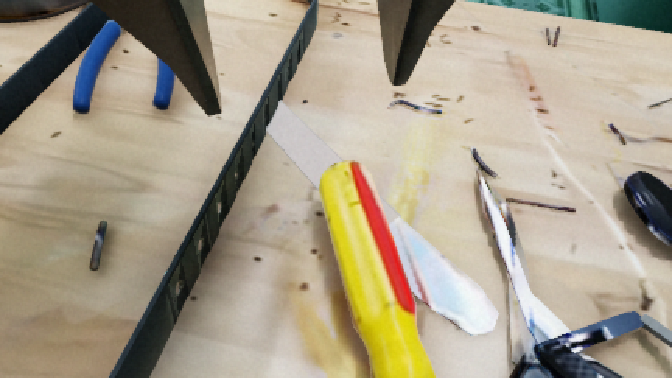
[request] Relative to the camera, is pixel x=2, y=106 nearer than pixel x=367, y=310? Write 1 for yes and 0 for no.
[reply] 0
[request] Relative to the camera, is pixel x=38, y=69 nearer than pixel x=339, y=171? Write 1 for yes and 0 for no.
[reply] 0
[request] Relative to the camera, is pixel x=381, y=255 nearer than the black leather belt at x=42, y=69? Write 1 for yes and 0 for no.
[reply] 1
